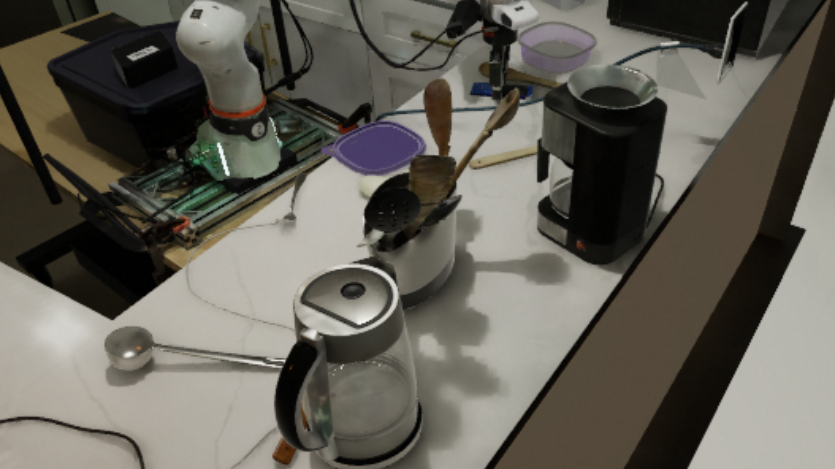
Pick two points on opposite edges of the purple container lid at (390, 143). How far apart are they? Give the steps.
Actual size ≈ 17.7 cm
Opposite edges: (339, 161), (419, 134)
Apparent size = sqrt((419 - 339)^2 + (161 - 134)^2) = 84 px
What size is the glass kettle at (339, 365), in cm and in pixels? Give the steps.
Actual size ≈ 24.7 cm
Opposite edges: (322, 269), (357, 459)
Apparent size = sqrt((357 - 322)^2 + (459 - 269)^2) = 193 px
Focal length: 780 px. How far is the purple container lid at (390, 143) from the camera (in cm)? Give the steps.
Depth = focal length * actual size / apparent size = 780 * 17.7 / 84 = 164.4 cm
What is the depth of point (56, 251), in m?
2.53
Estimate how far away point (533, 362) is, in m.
1.15
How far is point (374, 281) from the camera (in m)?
0.92
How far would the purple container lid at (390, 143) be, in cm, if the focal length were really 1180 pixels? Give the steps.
Depth = focal length * actual size / apparent size = 1180 * 17.7 / 84 = 248.6 cm
